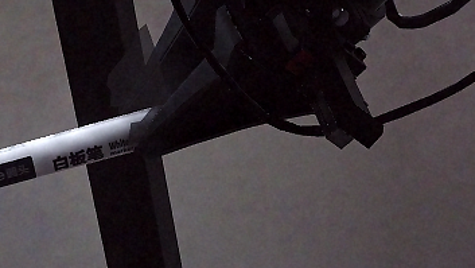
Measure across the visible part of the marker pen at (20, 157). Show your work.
Physical size ≈ 1.5 cm
Edge pixels: (17, 144), (27, 180)
Apparent size = √((27 - 17)² + (180 - 144)²) = 37 px
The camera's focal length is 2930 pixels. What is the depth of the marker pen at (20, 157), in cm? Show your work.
Depth = focal length × physical size / apparent size = 2930 × 1.5 / 37 = 118.8 cm
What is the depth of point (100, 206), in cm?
172.2
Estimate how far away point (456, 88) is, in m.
1.12
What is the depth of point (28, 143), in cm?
120.0
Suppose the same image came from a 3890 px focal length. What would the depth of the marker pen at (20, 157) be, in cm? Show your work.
Depth = focal length × physical size / apparent size = 3890 × 1.5 / 37 = 157.7 cm
